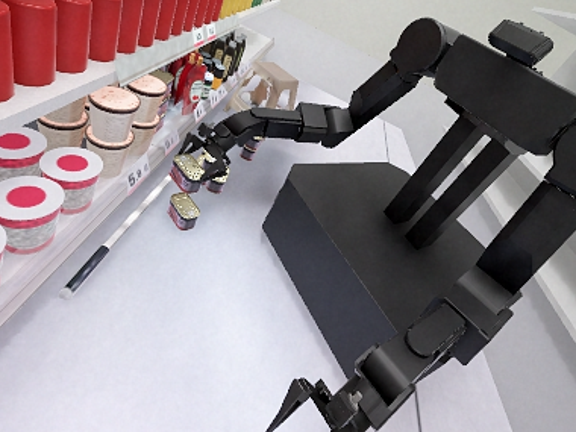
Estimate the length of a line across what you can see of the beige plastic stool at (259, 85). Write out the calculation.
True size ≈ 28.0 cm
Edges: (238, 87), (298, 84)
Size in the image = √((298 − 238)² + (87 − 84)²) = 60 px
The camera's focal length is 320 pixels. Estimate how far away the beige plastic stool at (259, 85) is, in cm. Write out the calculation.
Depth = focal length × true size / size in the image = 320 × 28.0 / 60 = 149.3 cm
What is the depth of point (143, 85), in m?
0.786
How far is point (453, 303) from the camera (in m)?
0.585
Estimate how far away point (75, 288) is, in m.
0.675
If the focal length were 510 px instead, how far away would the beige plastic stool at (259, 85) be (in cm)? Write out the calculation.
Depth = focal length × true size / size in the image = 510 × 28.0 / 60 = 238.0 cm
